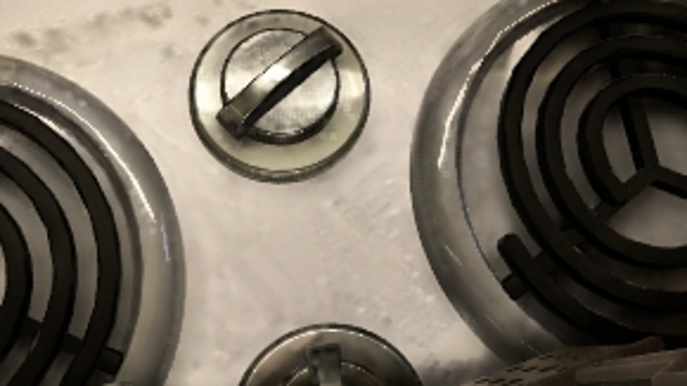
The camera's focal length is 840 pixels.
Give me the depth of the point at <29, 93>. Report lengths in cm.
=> approx. 22.6cm
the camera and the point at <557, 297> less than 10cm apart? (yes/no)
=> no
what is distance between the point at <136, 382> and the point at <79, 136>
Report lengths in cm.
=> approx. 6.9cm
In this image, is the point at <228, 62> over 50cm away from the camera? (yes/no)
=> no
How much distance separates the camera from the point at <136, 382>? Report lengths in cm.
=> approx. 21.1cm
